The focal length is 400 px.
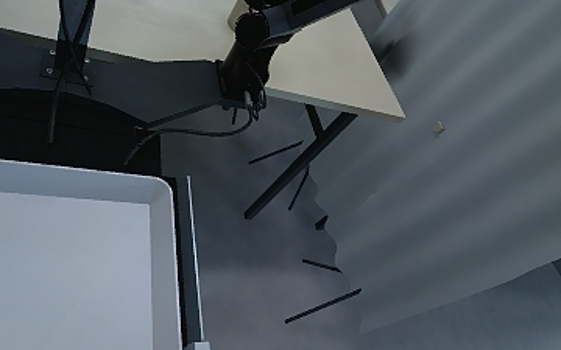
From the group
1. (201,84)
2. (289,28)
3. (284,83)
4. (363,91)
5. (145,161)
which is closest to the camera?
(145,161)

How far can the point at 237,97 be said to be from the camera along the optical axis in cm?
74.2

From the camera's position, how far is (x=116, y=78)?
62.8 centimetres

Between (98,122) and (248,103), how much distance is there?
25.7 cm

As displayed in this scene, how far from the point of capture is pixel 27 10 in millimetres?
653

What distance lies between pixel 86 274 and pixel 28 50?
36.0cm

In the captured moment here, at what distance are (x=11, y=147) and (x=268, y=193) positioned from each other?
1030mm

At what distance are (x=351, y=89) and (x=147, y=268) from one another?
29.69 inches

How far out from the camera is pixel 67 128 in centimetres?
56.0

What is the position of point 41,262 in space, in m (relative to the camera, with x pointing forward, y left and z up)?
(0.447, 0.280, -0.102)

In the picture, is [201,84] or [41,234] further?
[201,84]

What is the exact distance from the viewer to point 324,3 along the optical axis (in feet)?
1.923

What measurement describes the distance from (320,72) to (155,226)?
2.183ft

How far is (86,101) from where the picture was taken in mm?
585

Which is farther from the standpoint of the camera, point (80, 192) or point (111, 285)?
point (80, 192)

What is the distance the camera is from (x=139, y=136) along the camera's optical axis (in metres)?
0.617

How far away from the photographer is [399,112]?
113.7 cm

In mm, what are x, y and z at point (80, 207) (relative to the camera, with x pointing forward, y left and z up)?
(504, 263, -43)

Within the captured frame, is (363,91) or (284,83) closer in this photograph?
(284,83)

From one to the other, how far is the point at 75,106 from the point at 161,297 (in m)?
0.321

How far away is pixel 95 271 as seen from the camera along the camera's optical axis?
473mm

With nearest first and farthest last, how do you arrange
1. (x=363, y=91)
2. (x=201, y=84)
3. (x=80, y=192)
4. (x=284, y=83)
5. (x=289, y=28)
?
(x=80, y=192), (x=289, y=28), (x=201, y=84), (x=284, y=83), (x=363, y=91)

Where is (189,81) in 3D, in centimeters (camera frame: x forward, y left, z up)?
(71.2, 16.7, 17.1)
